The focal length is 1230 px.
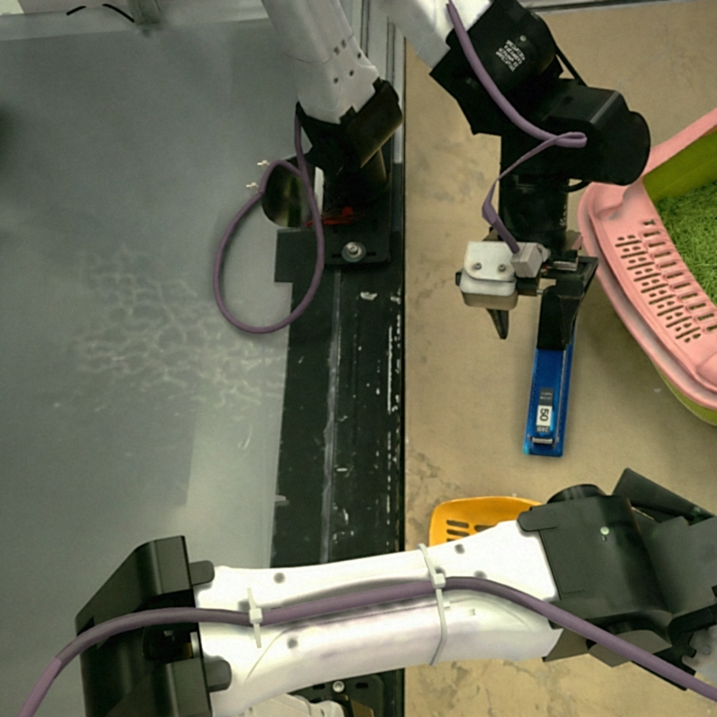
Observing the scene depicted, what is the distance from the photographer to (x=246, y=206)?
1.268 metres

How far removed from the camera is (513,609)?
0.610 meters

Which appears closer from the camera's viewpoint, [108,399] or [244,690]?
[244,690]

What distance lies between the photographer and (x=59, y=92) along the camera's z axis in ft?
4.611

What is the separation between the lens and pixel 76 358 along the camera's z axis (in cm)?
121.8

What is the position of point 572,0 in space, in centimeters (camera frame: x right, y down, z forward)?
(24.3, -40.6, 139.4)

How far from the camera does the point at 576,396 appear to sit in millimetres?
1125

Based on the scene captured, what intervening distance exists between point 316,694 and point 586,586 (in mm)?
444

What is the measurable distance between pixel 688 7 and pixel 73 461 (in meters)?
0.810

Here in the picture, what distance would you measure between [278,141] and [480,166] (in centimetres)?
22.1

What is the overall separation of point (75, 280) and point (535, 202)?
523mm

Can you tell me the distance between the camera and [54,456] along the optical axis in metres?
1.165

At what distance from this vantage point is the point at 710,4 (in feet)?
4.384

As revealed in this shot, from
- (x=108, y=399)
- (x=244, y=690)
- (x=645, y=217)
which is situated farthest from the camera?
(x=108, y=399)

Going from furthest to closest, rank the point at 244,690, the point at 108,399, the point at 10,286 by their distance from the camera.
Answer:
the point at 10,286 → the point at 108,399 → the point at 244,690

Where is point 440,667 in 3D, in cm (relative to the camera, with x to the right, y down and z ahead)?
(6.8, 25.6, 102.0)

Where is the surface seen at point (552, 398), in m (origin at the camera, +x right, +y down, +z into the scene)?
(0.170, 0.035, 1.082)

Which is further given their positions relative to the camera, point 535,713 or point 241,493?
point 241,493

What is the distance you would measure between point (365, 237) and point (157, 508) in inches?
13.30

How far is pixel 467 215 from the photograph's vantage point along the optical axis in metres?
1.245

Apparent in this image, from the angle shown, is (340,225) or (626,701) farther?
(340,225)

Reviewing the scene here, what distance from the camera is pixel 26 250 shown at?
129.6cm

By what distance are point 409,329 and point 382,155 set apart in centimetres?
20.7
